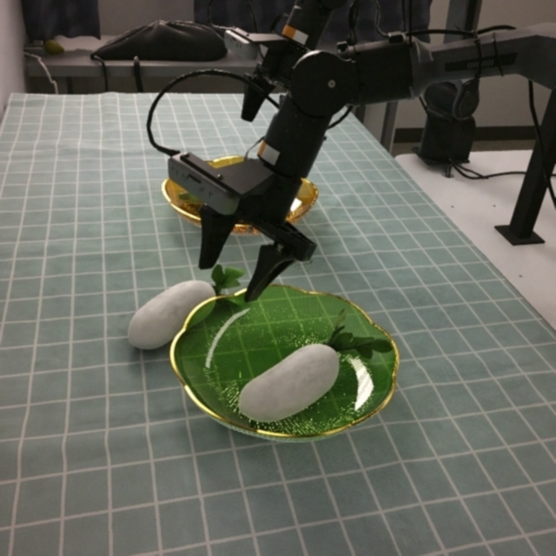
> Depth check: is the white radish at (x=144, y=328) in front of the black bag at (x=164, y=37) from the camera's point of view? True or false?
True
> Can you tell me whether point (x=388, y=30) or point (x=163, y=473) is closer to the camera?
Point (x=163, y=473)
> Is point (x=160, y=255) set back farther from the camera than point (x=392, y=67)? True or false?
True
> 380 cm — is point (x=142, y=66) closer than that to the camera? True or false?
True
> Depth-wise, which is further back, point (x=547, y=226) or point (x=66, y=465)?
Point (x=547, y=226)
